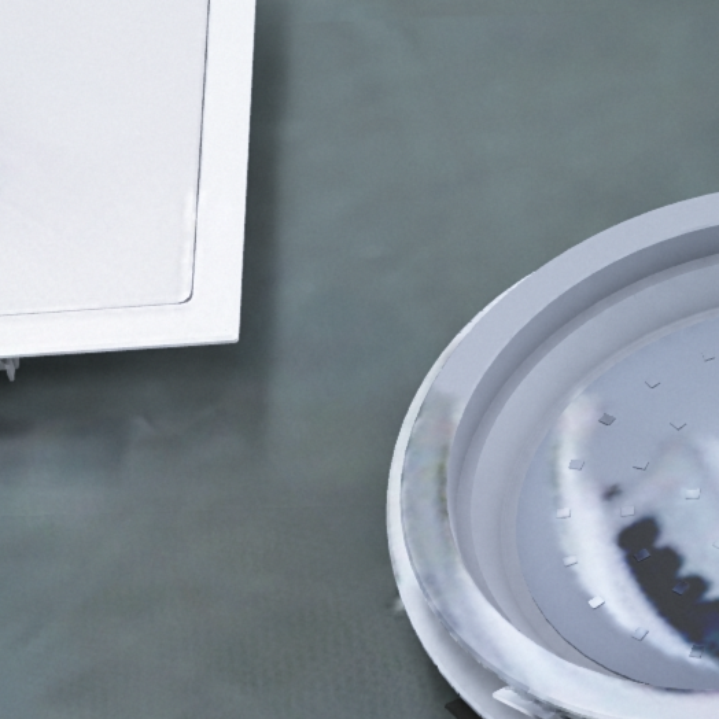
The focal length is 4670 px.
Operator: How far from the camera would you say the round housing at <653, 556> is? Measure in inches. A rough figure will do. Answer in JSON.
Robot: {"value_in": 44}
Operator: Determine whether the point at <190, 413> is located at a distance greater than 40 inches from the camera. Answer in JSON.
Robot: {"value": true}
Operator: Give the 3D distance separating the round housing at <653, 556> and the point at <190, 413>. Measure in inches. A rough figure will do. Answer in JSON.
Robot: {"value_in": 6}
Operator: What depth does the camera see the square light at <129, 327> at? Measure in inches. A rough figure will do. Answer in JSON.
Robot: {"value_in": 46}
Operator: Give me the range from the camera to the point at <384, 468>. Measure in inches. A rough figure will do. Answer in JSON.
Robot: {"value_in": 47}
